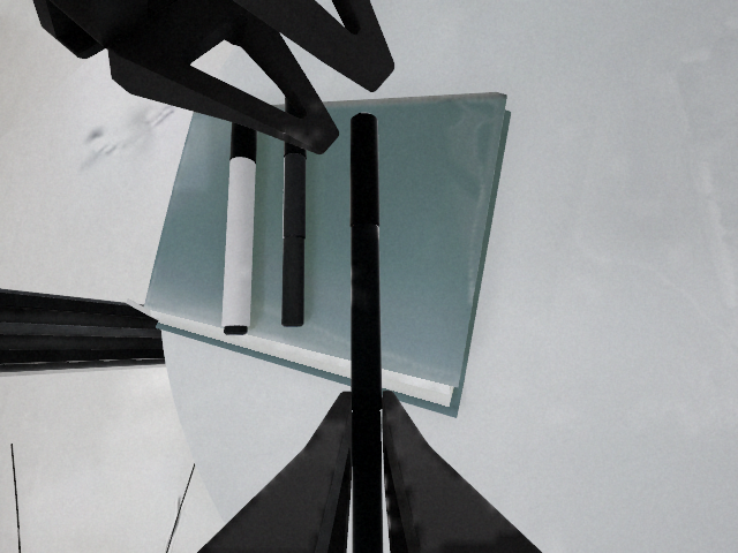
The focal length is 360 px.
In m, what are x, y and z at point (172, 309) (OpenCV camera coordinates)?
(-0.128, 0.021, 0.237)

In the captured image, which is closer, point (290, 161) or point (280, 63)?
point (280, 63)

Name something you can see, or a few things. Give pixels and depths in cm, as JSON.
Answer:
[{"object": "black marker", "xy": [364, 513], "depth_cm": 10.0}, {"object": "white marker", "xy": [246, 190], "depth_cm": 21.6}]

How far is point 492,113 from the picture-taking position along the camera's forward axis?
0.591 ft

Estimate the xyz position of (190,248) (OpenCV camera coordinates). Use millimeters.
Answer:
(-117, -19, 239)

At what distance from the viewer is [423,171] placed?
0.616 feet

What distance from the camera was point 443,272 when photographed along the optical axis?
0.175m

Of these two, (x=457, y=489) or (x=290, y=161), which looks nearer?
(x=457, y=489)

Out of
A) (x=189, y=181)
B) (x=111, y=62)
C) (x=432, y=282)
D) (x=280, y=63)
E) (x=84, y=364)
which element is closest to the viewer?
(x=111, y=62)

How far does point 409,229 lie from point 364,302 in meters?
0.081

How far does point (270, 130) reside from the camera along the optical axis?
0.465 feet

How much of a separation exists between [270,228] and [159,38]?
10.6 centimetres

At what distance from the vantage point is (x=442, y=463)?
0.069 metres

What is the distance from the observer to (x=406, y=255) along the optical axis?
18.3 cm

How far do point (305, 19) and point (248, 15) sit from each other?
0.223ft

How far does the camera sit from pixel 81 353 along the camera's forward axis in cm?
50.0

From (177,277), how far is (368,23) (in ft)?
0.642

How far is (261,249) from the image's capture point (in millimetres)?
217
